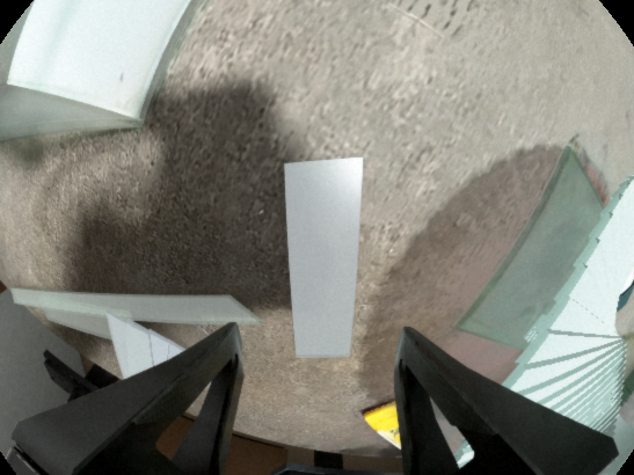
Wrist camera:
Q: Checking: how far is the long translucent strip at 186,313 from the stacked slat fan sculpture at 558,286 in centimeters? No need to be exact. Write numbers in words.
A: Thirty-three centimetres.
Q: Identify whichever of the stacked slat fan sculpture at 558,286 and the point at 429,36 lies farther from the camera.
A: The stacked slat fan sculpture at 558,286.
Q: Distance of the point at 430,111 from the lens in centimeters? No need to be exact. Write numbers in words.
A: Thirteen centimetres.
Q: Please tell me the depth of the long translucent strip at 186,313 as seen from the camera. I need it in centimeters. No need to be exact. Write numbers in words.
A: Seventeen centimetres.
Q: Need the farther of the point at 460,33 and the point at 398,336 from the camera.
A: The point at 398,336.
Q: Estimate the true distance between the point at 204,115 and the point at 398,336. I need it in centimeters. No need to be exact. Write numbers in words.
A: Twenty-one centimetres.
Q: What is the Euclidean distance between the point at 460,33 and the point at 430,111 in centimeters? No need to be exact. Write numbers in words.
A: Six centimetres.
